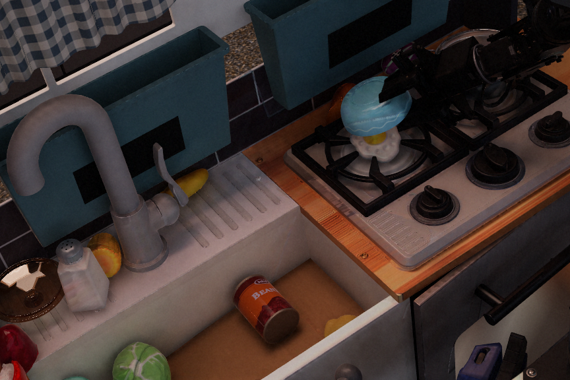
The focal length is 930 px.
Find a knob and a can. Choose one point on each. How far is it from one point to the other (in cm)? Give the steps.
Knob: at (555, 126), depth: about 94.6 cm
Can: at (247, 296), depth: about 95.3 cm
Gap in the image plane: about 36.0 cm
Depth gap = 95.3 - 94.6 = 0.7 cm
Total distance = sqrt(gap in the image plane^2 + depth gap^2) = sqrt(36.0^2 + 0.7^2) = 36.0 cm
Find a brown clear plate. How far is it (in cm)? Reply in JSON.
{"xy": [26, 278], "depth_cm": 94.0}
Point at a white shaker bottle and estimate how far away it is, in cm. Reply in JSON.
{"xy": [89, 293], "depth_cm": 89.6}
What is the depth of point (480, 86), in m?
0.968
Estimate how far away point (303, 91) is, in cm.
99.9
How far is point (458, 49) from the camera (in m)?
0.890
